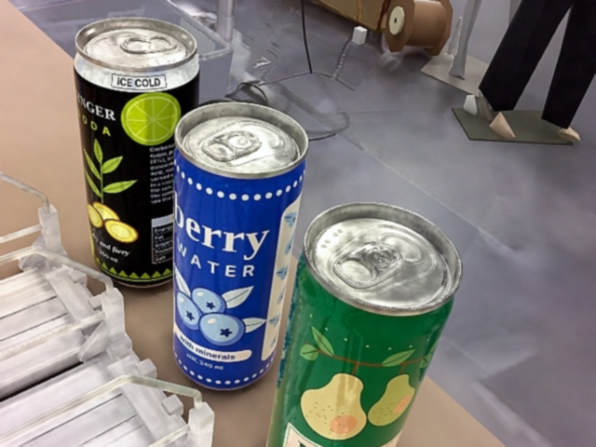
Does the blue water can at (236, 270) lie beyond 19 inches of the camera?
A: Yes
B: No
B
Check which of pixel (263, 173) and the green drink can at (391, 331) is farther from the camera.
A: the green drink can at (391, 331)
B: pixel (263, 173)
B
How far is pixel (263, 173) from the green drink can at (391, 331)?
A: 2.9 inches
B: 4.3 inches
A
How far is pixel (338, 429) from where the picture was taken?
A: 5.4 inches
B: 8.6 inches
B
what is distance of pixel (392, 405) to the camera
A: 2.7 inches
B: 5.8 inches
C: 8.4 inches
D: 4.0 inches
C
